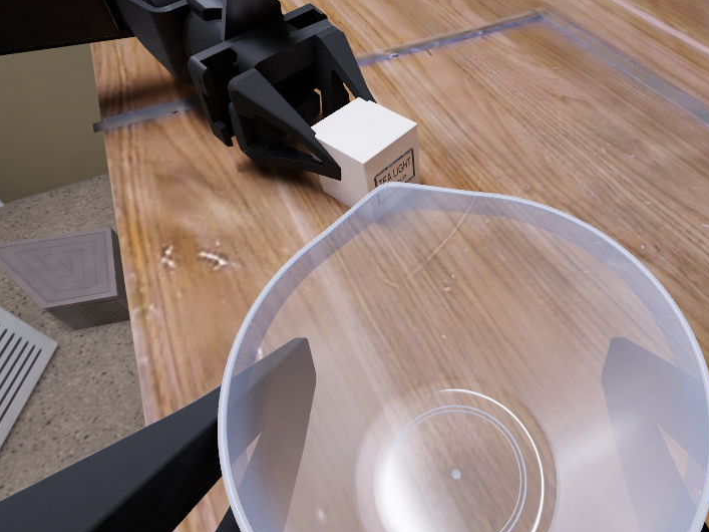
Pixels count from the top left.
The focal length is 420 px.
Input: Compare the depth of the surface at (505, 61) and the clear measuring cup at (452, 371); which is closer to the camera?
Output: the clear measuring cup at (452, 371)
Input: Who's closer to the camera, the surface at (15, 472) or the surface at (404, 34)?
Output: the surface at (404, 34)
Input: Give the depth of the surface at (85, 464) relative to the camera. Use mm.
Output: 60 millimetres
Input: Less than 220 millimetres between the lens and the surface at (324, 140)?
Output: no
